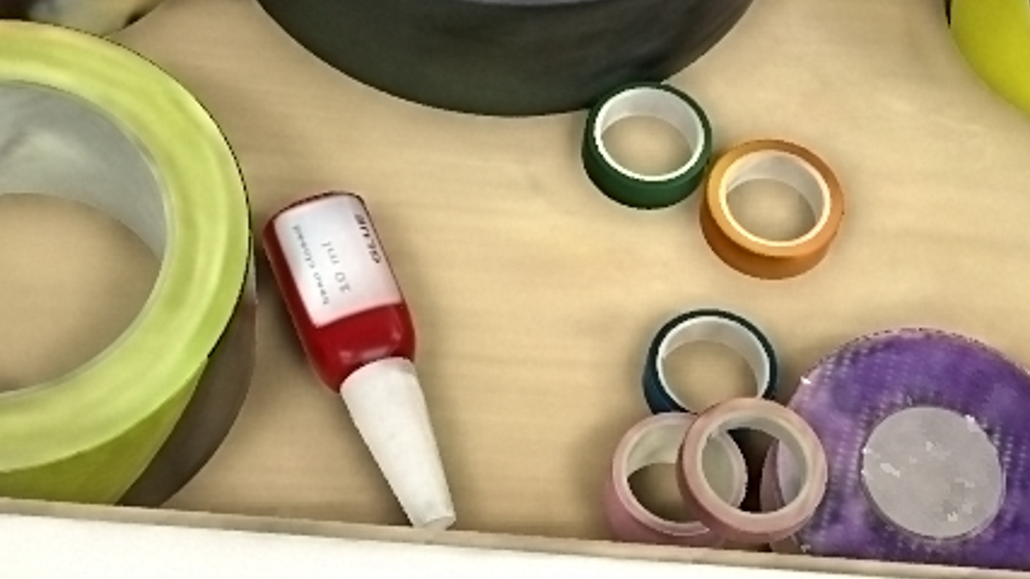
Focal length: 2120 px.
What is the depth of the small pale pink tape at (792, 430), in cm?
48.1
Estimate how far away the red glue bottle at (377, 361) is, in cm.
50.9
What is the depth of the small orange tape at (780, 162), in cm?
51.9
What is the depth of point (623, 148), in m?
0.54
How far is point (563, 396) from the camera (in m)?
0.51
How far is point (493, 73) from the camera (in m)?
0.53
